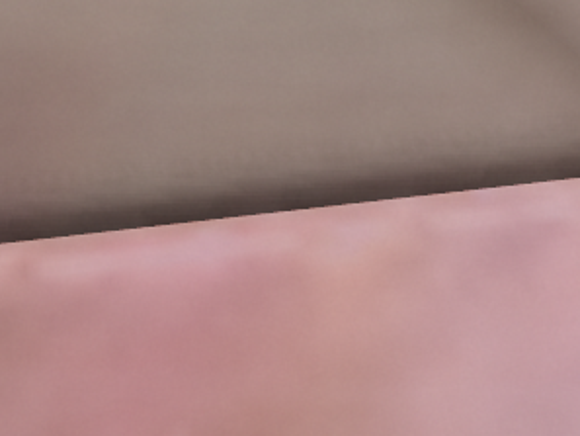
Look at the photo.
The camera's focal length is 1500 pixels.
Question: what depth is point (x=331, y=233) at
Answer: 4.5 inches

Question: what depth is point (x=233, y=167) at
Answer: 4.7 inches

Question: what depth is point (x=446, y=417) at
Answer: 3.9 inches

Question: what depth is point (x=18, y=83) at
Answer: 4.3 inches

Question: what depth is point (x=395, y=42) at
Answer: 4.4 inches

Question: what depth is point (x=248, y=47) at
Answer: 4.3 inches

